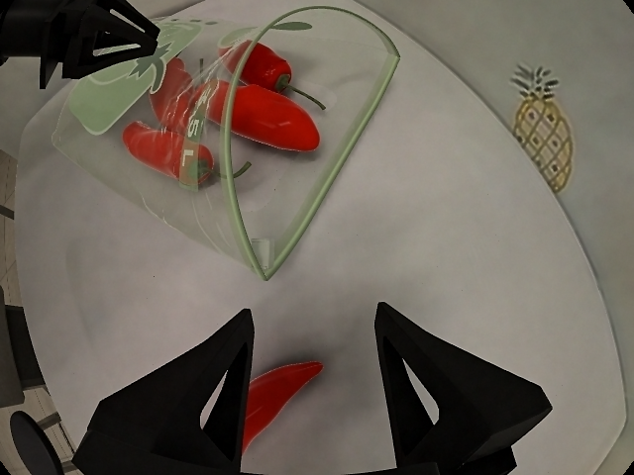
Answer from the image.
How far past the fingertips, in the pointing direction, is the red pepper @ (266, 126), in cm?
11.3 centimeters

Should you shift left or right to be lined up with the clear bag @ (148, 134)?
Left

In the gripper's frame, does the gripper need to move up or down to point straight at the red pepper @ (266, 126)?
Up

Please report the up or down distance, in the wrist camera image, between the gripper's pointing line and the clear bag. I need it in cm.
Up by 7.8 centimeters

